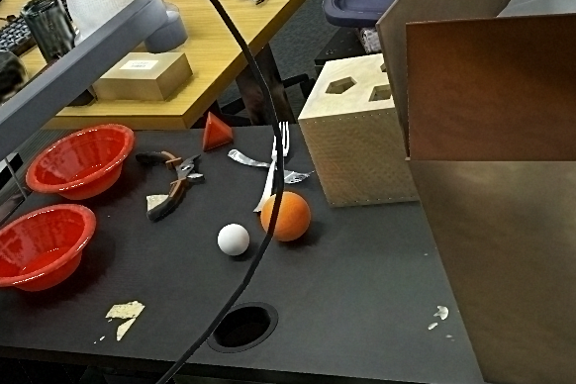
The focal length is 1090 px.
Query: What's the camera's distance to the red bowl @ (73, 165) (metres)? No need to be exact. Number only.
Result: 1.7
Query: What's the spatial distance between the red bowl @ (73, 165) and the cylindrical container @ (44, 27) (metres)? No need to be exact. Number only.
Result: 0.4
